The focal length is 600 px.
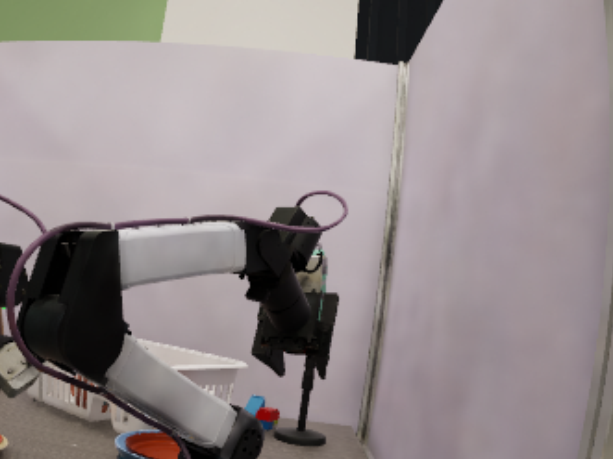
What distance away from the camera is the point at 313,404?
1445mm

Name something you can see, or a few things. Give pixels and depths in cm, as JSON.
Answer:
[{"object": "black microphone stand", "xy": [315, 439], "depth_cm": 114.2}]

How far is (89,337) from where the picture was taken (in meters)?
0.475

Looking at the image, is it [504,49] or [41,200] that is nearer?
[504,49]

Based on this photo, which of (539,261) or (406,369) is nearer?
(539,261)

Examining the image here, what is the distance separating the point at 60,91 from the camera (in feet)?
4.975

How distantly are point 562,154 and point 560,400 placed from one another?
0.245m

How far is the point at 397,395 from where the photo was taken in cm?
117.8

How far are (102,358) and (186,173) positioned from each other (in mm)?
1055

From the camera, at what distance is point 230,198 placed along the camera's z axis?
1.497 meters

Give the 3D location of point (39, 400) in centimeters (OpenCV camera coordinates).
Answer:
(-54.9, 34.7, 111.1)

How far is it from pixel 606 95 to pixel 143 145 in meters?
1.229

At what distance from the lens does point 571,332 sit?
50.8 centimetres

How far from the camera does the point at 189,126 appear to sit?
59.68 inches

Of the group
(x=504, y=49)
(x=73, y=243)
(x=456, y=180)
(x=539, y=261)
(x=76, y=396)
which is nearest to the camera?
(x=73, y=243)

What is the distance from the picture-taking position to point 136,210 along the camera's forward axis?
1.485 meters

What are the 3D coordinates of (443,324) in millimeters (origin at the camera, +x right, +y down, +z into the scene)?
(221, 148, 936)

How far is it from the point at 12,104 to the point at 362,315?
1109 millimetres
